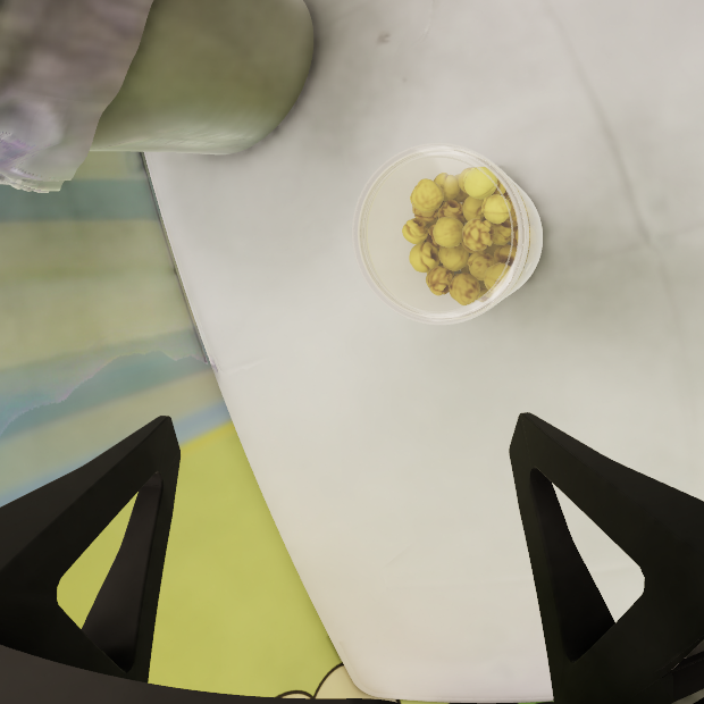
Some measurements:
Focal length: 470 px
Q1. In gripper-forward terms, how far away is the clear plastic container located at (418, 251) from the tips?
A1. 14.8 centimetres

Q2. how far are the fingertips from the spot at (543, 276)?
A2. 26.7 centimetres

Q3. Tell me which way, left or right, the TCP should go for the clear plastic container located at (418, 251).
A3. right

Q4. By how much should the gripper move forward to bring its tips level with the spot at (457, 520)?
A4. 16.6 centimetres

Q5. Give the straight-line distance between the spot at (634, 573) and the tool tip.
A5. 37.6 centimetres

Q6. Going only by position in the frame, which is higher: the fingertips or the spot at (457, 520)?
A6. the fingertips

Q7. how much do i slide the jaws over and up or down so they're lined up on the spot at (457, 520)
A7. 10.6 centimetres right, 26.7 centimetres down

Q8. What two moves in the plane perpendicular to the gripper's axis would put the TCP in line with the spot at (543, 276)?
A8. 15.3 centimetres right, 4.8 centimetres down

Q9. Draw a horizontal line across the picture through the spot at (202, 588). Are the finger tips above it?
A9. yes

